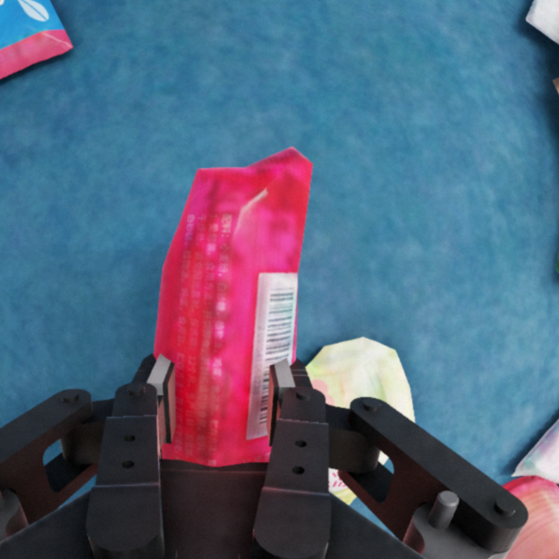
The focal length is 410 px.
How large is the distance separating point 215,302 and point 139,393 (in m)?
0.036

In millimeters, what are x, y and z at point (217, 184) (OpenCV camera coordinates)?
(-19, -30, 126)

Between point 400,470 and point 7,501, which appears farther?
point 400,470

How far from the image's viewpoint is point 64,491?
0.286ft

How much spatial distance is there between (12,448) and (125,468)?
0.031m

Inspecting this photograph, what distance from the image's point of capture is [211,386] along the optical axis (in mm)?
126

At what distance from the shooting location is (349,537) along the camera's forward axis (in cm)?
6.2

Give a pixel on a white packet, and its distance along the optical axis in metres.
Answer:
[553, 25], 0.205 metres

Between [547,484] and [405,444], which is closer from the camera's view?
[405,444]

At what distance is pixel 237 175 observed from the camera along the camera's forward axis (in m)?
0.129

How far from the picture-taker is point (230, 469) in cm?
8.0

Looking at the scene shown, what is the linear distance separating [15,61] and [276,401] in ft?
0.783

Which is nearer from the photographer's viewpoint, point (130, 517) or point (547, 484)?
point (130, 517)

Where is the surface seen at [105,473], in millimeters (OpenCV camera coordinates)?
(-32, 36, 65)

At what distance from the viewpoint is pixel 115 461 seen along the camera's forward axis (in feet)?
0.226

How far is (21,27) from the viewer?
0.176m

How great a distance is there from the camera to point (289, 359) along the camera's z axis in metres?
0.141

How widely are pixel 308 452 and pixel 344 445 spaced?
0.031m
